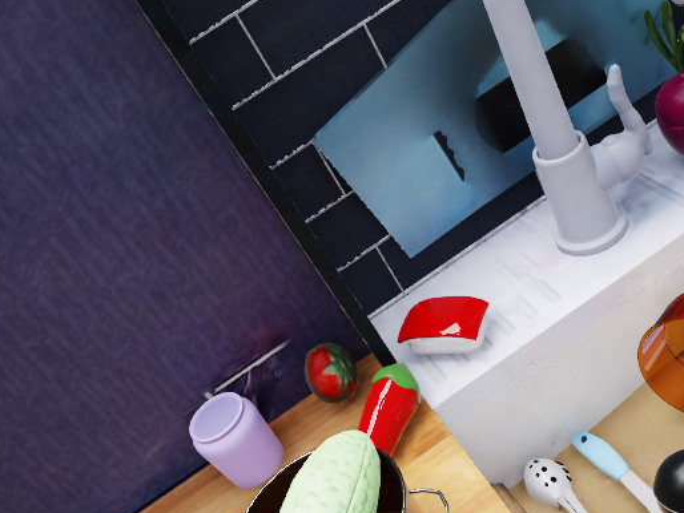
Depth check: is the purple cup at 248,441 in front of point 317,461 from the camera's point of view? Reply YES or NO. NO
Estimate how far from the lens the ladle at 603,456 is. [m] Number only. 0.554
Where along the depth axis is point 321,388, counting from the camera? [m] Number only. 0.564
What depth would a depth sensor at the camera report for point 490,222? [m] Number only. 0.650
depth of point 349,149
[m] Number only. 0.576
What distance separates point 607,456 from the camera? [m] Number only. 0.551
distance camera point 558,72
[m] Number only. 0.605
